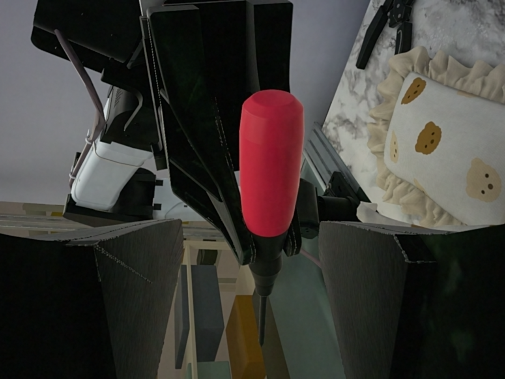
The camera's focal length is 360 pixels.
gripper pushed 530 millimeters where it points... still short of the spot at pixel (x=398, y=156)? no
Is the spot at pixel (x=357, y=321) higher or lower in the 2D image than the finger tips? lower
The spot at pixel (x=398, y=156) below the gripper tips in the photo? no
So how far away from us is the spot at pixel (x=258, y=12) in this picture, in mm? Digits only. 170
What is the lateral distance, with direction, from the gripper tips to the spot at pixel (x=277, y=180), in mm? 11 to the right
